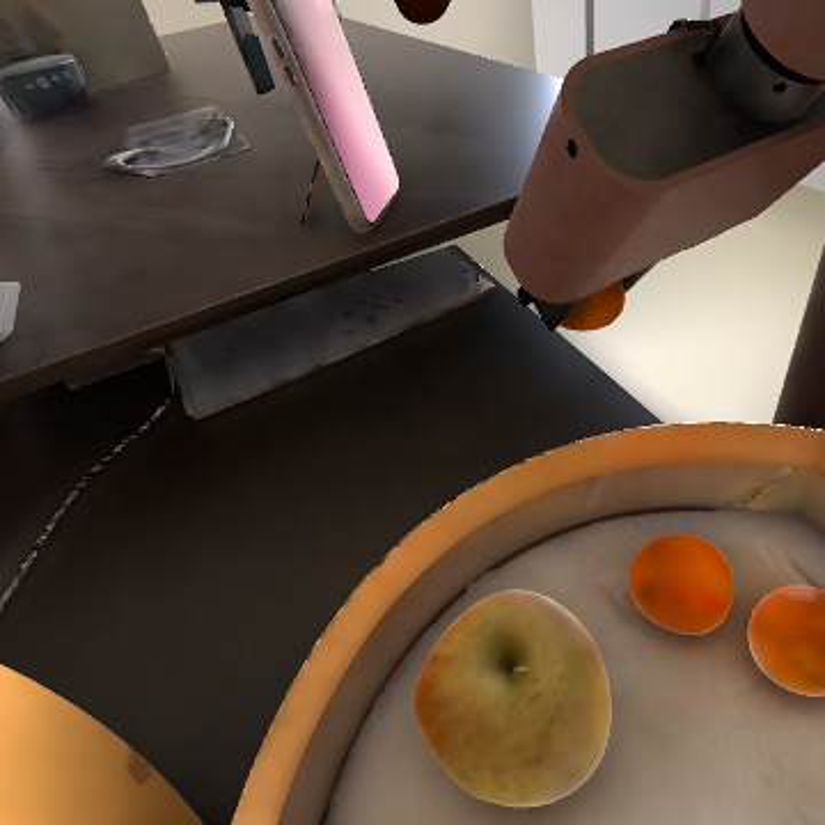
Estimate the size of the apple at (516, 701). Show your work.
Physical size ≈ 7.2 cm
Edges: (445, 630), (590, 775)
Size in the image = √((590 − 445)² + (775 − 630)²) = 205 px
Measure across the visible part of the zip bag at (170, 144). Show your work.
Physical size ≈ 12.8 cm
Edges: (103, 161), (234, 128)
Size in the image = √((234 − 103)² + (161 − 128)²) = 135 px
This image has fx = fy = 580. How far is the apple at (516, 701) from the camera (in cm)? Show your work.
Depth = focal length × physical size ÷ size in the image = 580 × 7.2 ÷ 205 = 20.4 cm
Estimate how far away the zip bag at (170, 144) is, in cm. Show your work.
Depth = focal length × physical size ÷ size in the image = 580 × 12.8 ÷ 135 = 55.0 cm
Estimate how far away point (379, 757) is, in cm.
24.8
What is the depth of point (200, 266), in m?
0.38
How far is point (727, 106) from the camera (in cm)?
18.1
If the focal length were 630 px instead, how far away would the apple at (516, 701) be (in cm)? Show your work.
Depth = focal length × physical size ÷ size in the image = 630 × 7.2 ÷ 205 = 22.1 cm
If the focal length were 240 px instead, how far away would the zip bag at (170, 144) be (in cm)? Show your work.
Depth = focal length × physical size ÷ size in the image = 240 × 12.8 ÷ 135 = 22.8 cm
